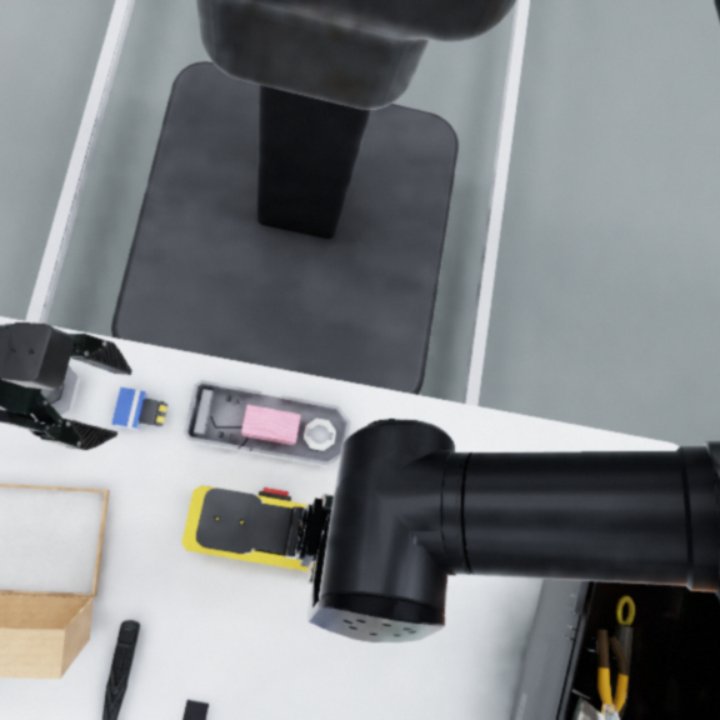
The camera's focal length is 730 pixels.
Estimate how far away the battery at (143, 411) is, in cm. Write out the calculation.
Real size ≈ 5.7 cm
Edges: (116, 405), (166, 417)
Size in the image = sqrt((166 - 116)^2 + (417 - 405)^2) = 51 px
Depth = focal length * real size / size in the image = 730 * 5.7 / 51 = 81.6 cm
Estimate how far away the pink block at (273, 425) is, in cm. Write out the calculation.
Real size ≈ 6.3 cm
Edges: (243, 420), (297, 429)
Size in the image = sqrt((297 - 243)^2 + (429 - 420)^2) = 55 px
Depth = focal length * real size / size in the image = 730 * 6.3 / 55 = 83.6 cm
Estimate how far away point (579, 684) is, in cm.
84.4
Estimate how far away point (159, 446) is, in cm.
86.3
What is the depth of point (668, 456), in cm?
40.5
